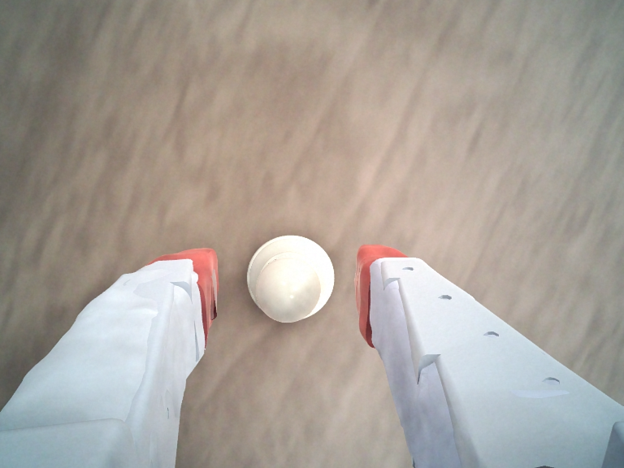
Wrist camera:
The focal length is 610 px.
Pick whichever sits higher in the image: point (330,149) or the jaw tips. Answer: point (330,149)
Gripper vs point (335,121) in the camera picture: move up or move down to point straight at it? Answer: up
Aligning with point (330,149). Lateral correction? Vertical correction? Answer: 1 cm right and 1 cm up
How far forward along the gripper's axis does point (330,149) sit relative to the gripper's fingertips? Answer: ~4 cm
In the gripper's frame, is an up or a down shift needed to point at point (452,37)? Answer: up
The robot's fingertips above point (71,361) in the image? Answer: yes
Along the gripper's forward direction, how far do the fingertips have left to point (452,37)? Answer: ~5 cm
